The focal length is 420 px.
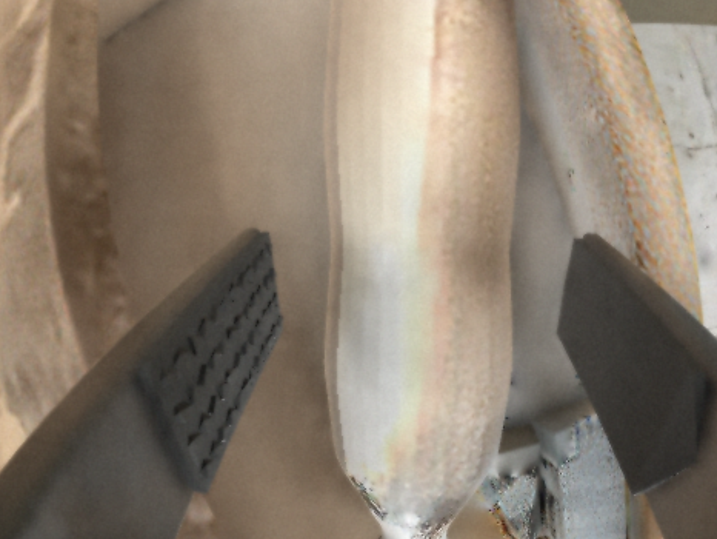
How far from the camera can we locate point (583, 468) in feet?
0.41

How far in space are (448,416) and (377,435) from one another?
0.02 m

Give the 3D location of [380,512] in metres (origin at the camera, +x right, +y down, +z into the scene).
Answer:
(0.005, 0.074, 0.114)

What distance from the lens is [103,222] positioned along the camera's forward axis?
0.09 meters

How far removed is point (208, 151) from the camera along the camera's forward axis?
16.8 centimetres

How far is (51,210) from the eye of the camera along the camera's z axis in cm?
7.8

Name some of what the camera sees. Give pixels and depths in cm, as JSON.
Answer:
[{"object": "bottle", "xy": [394, 378], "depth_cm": 9.9}]

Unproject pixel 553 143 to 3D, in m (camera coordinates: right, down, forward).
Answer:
(0.063, -0.043, 0.125)

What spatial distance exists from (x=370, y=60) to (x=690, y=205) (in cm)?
105.4

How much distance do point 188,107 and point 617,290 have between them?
0.18m

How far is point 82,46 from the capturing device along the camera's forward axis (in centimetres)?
8.9

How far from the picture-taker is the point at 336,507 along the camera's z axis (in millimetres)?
167

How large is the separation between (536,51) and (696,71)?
3.668 ft

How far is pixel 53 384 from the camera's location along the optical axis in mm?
81

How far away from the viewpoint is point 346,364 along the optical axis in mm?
107

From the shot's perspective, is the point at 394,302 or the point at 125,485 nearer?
the point at 125,485

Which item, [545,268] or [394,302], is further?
[545,268]

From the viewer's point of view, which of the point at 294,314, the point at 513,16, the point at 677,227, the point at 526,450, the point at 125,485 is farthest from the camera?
the point at 294,314
